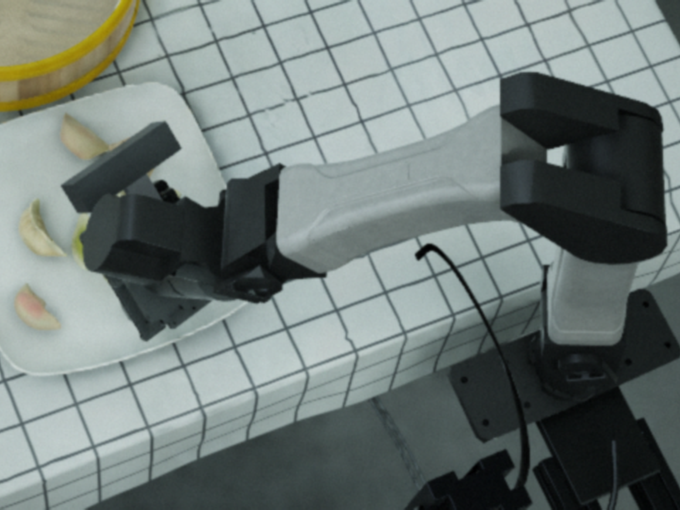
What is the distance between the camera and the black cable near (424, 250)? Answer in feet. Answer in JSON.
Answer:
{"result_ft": 2.9}
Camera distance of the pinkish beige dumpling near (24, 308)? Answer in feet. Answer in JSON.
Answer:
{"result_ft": 4.5}
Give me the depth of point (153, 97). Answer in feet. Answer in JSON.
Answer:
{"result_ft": 4.9}
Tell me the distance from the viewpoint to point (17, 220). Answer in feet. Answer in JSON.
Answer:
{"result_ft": 4.7}
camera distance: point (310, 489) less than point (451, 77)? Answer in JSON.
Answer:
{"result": false}
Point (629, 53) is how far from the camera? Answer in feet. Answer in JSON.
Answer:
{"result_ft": 5.2}
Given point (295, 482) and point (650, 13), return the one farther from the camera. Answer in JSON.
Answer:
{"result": "point (295, 482)"}
